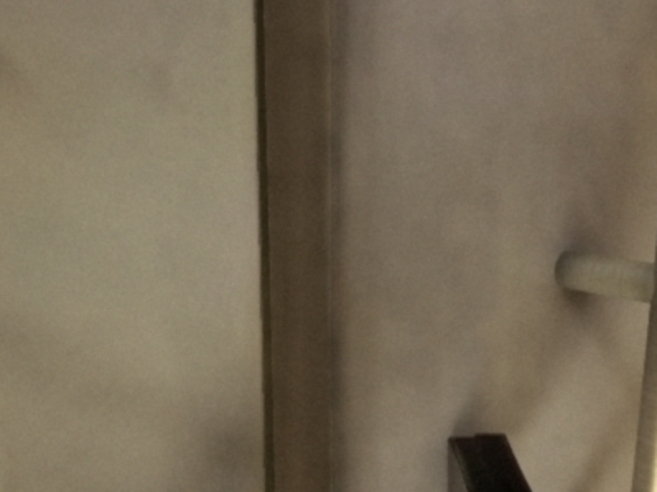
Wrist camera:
For my depth test, please say which of the spot at 353,267 and the spot at 636,402 is the farther object.
Answer: spot at 636,402
Depth ordering question: the spot at 606,219 in front of the spot at 305,9 relative to the camera? (Y/N)
Answer: N
What's the camera's distance to the spot at 277,226? Give it in centimeters. Digits only.
Answer: 14.7
How far is the spot at 277,226 to the spot at 353,267? Give it in centimeters. Digits only.
Answer: 1.8
What's the straight distance from the spot at 305,9 over to the spot at 636,402? Give it in centimeters. Digits only.
Answer: 15.4
